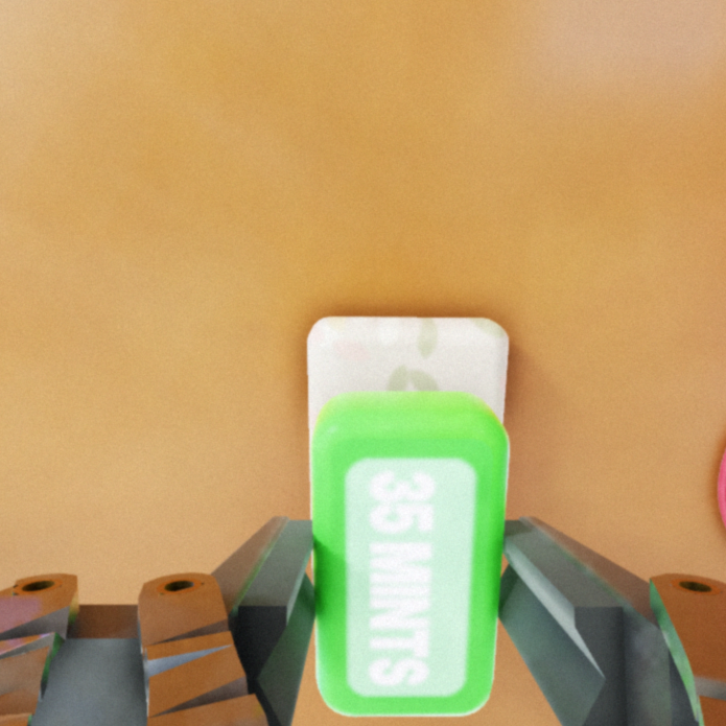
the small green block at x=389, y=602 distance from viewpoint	12 cm.
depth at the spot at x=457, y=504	11 cm.
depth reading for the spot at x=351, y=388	15 cm.
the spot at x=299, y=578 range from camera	9 cm.
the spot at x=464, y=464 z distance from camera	11 cm.
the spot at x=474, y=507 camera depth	11 cm.
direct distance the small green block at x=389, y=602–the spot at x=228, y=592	5 cm.
